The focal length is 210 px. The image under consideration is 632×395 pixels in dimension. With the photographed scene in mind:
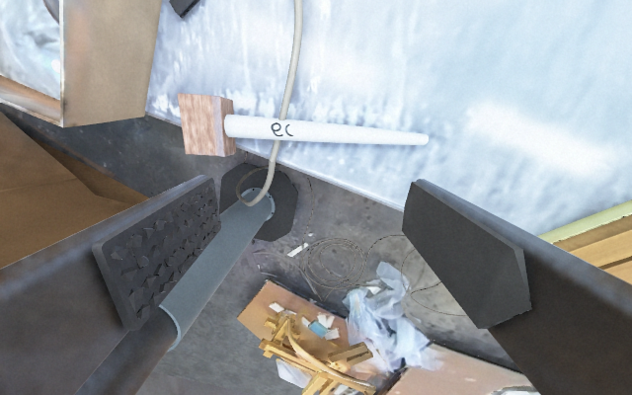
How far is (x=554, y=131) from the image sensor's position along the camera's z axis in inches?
12.99

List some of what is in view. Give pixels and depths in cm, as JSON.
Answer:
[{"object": "pale yellow-green strip", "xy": [555, 238], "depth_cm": 36.5}, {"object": "beige hose", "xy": [287, 93], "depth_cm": 30.6}, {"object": "wooden mallet", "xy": [204, 133], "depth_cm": 31.8}]

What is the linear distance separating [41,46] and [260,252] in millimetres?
1213

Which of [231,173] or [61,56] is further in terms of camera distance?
[231,173]

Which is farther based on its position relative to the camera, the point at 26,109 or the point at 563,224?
the point at 563,224

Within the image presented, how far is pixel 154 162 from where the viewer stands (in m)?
1.197

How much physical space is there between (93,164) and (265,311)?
137.4 centimetres

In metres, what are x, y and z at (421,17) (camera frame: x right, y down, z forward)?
(0.150, -0.258, 0.295)

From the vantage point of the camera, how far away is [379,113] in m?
0.339

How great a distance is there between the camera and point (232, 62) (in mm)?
330

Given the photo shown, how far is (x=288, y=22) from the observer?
308mm

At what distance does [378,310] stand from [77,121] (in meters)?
1.481

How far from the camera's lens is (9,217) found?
0.699 meters

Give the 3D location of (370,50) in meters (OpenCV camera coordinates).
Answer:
(0.083, -0.222, 0.312)

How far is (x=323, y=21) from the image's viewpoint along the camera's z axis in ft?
0.999

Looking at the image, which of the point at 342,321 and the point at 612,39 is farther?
the point at 342,321

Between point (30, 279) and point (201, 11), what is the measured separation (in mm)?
424

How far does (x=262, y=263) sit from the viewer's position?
4.504 feet
